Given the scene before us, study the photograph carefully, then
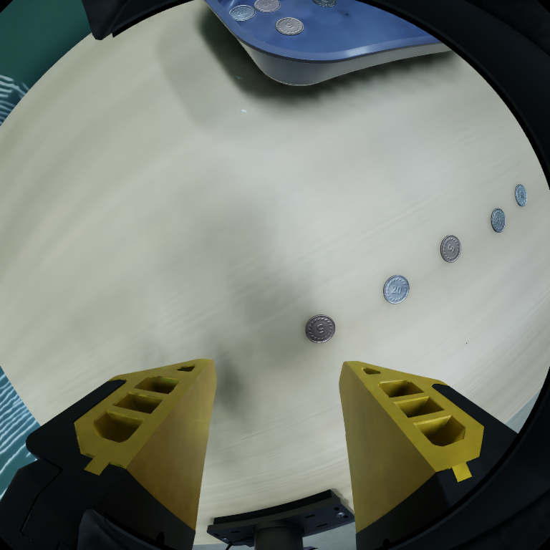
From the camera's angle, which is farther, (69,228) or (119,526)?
(69,228)

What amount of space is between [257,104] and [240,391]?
236 mm

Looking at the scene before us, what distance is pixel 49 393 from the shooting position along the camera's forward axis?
0.709 ft

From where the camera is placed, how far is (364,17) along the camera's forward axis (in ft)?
0.481

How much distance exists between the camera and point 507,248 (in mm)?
194

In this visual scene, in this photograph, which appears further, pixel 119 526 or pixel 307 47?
pixel 307 47

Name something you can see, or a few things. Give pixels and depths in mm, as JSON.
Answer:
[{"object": "coin", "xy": [316, 325], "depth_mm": 200}]

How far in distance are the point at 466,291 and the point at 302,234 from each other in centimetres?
16.7

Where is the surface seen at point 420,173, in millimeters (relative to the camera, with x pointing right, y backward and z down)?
(120, -181, -83)

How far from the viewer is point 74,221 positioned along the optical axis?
182mm

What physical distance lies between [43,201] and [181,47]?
0.193 metres

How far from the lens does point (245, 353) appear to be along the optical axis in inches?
8.09

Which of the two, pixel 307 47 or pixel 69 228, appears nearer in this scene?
pixel 307 47

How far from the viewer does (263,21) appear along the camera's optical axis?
0.148m

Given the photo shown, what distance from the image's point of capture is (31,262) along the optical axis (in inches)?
7.36

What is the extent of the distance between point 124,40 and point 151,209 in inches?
7.33

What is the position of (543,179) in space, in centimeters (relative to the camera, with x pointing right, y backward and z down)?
(32.4, -17.9, -11.5)

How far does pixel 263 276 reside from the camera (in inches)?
7.64
